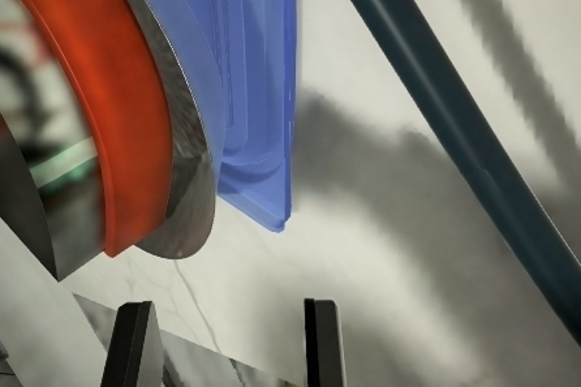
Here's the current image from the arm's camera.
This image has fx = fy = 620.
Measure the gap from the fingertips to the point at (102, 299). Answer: 371 millimeters.
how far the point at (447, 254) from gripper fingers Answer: 83 millimeters.
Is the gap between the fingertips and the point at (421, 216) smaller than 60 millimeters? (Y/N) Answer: N.
